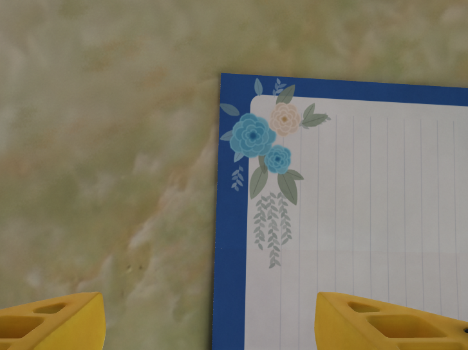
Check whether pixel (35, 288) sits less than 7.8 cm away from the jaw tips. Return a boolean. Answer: false
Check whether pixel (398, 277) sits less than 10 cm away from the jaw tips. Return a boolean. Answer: false
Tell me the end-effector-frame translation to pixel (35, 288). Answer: left by 8.1 cm, down by 3.8 cm, forward by 6.1 cm
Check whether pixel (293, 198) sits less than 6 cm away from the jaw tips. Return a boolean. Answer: false
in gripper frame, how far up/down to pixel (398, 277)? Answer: down by 4.1 cm
